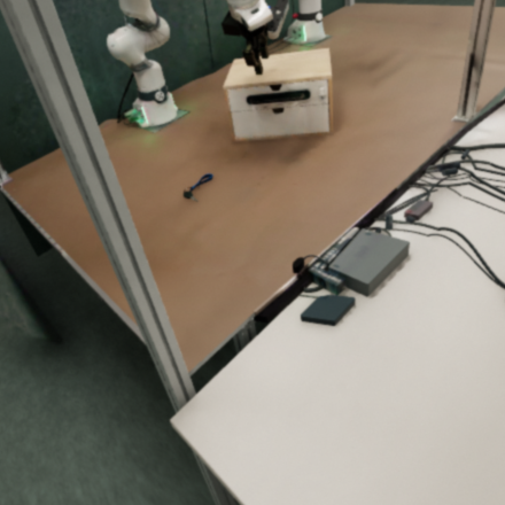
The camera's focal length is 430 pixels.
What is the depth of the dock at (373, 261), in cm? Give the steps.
Real span ≈ 11.0 cm
Opposite edges: (351, 241), (389, 275)
Span in the image = √((389 - 351)² + (275 - 241)²) = 51 px
Depth = focal length × real span / span in the image = 430 × 11.0 / 51 = 92.7 cm
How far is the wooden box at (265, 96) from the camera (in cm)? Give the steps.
Real span ≈ 34.6 cm
Opposite edges: (225, 99), (332, 91)
Span in the image = √((332 - 225)² + (99 - 91)²) = 107 px
Depth = focal length × real span / span in the image = 430 × 34.6 / 107 = 139.0 cm
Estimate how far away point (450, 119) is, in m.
1.38
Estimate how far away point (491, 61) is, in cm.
165.5
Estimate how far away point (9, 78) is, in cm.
155.9
